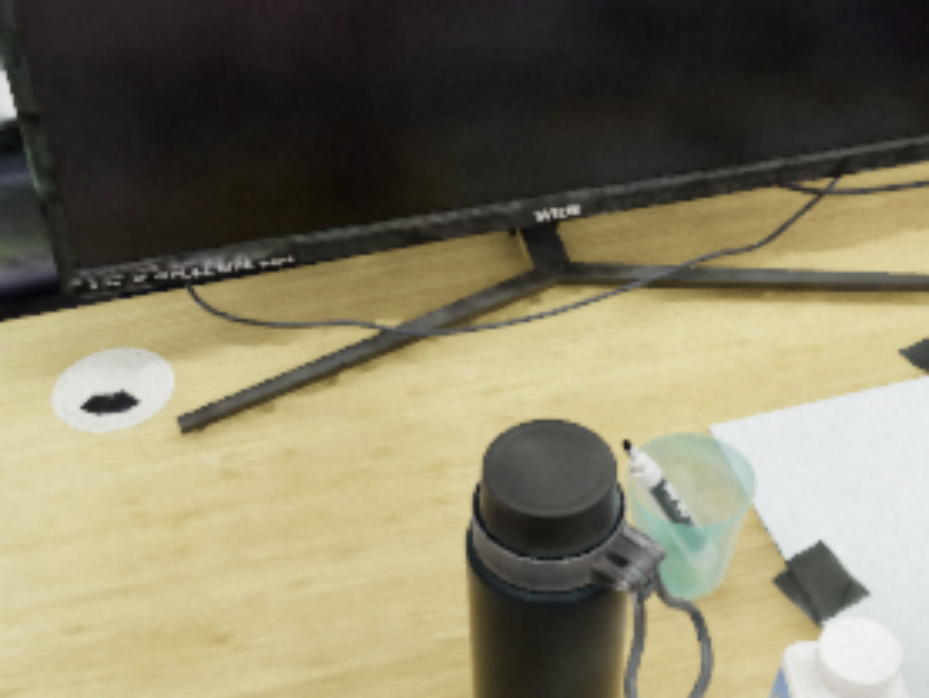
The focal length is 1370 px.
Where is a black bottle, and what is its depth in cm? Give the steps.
Position in the image: (568, 666)
Edge pixels: (469, 640), (710, 640)
Size in pixels = 710 - 469 = 241 px
Physical size ≈ 12.0 cm
Depth = focal length * physical size / size in pixels = 1370 * 12.0 / 241 = 68.2 cm
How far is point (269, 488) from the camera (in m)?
0.951
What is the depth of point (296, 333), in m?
1.066
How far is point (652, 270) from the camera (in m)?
1.072
